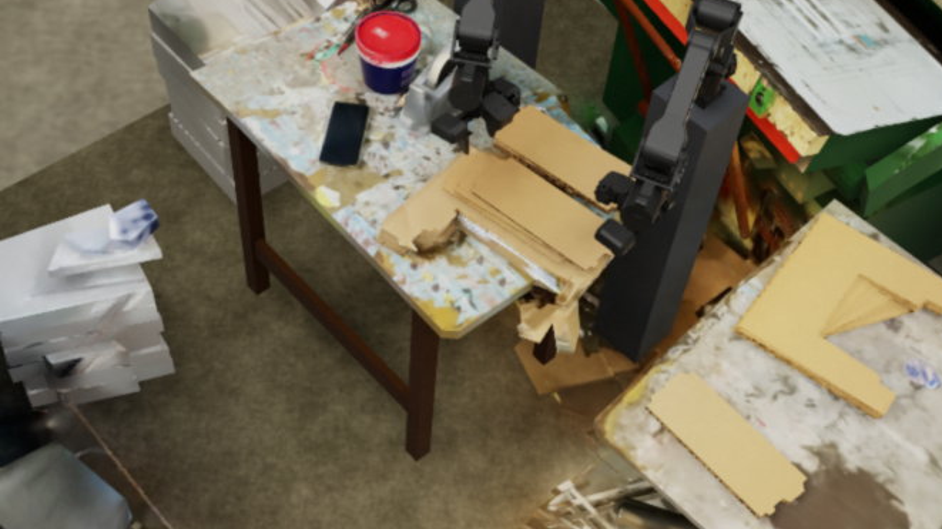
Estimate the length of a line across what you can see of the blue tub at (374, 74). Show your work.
Actual span ≈ 10.5 cm
Edges: (362, 70), (414, 72)
Span in the image = √((414 - 362)² + (72 - 70)²) = 52 px
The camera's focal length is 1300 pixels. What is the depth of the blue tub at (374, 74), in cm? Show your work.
Distance from the camera = focal length · actual span / span in the image = 1300 · 10.5 / 52 = 262.5 cm
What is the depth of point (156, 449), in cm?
292.2
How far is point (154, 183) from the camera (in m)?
3.354
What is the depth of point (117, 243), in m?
2.706
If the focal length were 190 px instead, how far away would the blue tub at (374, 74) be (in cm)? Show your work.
Distance from the camera = focal length · actual span / span in the image = 190 · 10.5 / 52 = 38.4 cm
